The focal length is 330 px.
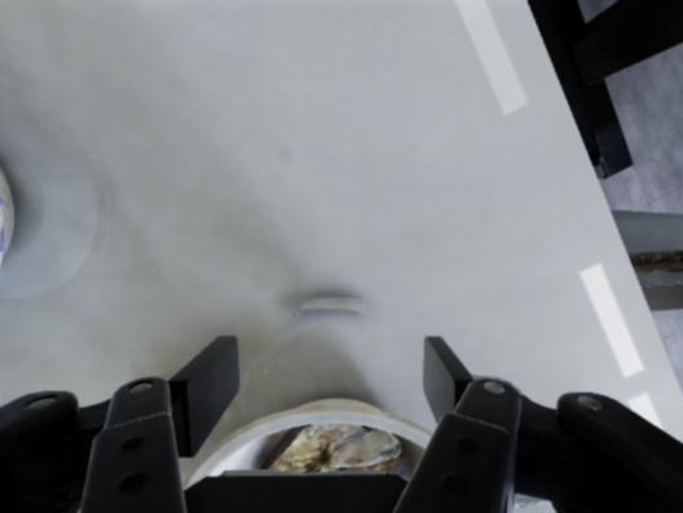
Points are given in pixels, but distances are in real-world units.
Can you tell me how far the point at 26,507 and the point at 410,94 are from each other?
0.197 metres

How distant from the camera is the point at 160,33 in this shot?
168 mm

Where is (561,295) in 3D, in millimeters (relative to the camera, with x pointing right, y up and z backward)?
(128, -23, -188)

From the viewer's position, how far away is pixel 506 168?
0.176m

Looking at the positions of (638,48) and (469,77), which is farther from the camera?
(638,48)

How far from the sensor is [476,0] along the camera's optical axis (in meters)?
0.161

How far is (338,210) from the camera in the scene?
18.2 cm

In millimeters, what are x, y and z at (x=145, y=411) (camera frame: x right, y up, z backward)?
(-41, -32, -70)

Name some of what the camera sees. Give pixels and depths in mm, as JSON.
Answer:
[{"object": "short white strip", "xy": [362, 307], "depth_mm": 178}]

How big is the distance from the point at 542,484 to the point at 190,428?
8.6cm

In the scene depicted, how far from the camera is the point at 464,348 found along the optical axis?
0.639 feet

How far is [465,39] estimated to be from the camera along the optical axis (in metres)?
0.165

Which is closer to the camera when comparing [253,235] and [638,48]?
[253,235]

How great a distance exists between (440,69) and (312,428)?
0.194 meters

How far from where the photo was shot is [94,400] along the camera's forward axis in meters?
0.206

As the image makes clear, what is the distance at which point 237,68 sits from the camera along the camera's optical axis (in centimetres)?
17.0

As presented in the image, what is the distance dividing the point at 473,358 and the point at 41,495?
190mm

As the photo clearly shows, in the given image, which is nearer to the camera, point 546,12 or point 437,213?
point 437,213
